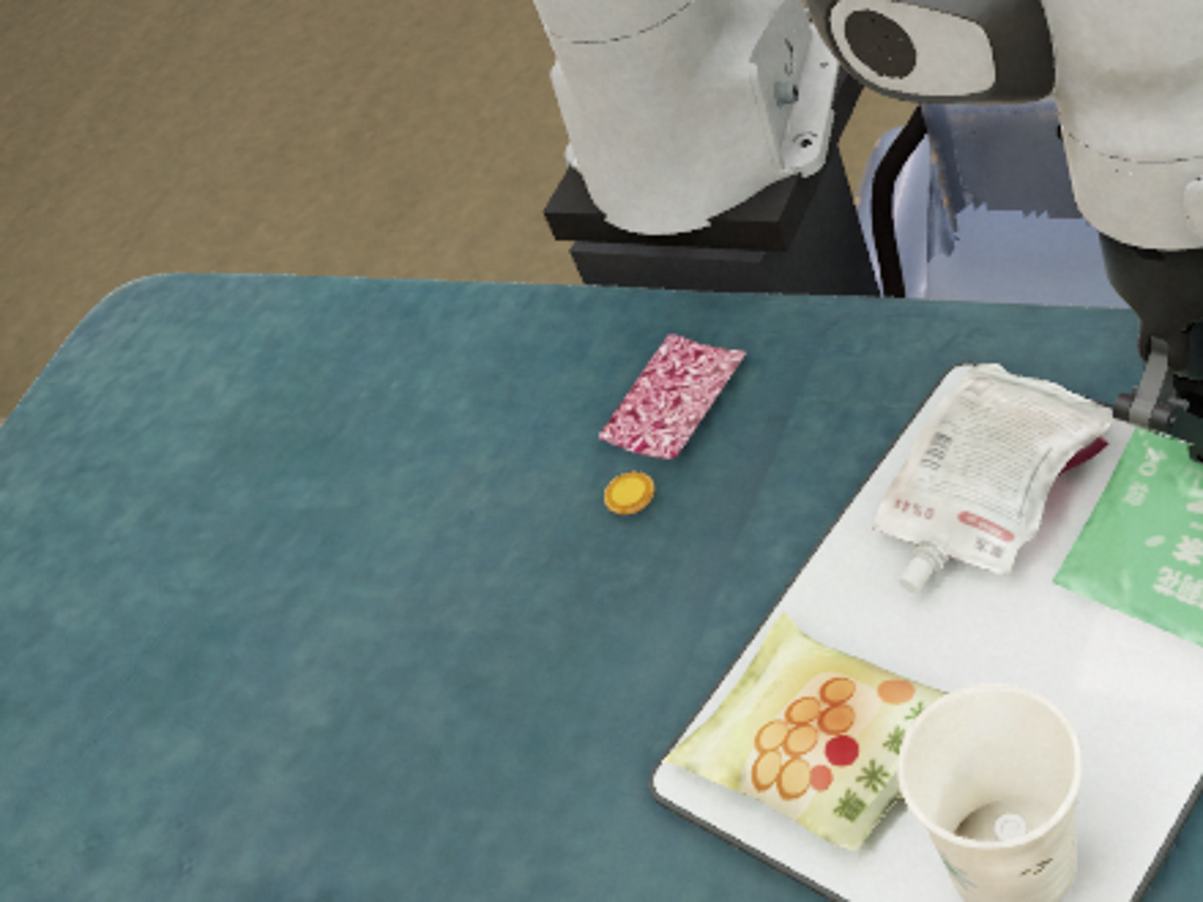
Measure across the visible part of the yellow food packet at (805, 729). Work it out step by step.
Physical size: about 8.5 cm
Edge pixels: (768, 805), (844, 650)
Size in the image = sqrt((844 - 768)^2 + (805 - 650)^2) = 173 px
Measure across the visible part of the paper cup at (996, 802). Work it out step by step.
Physical size: about 6.5 cm
Edge pixels: (905, 802), (1076, 802)
Size in the image = 1076 - 905 = 171 px
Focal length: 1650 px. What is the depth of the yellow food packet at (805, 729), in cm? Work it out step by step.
Distance = focal length * physical size / size in the image = 1650 * 8.5 / 173 = 81.1 cm
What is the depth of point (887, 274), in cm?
114.6
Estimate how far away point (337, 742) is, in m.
0.89
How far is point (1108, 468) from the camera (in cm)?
83.5
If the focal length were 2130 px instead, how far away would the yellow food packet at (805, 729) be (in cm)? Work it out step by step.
Distance = focal length * physical size / size in the image = 2130 * 8.5 / 173 = 104.7 cm
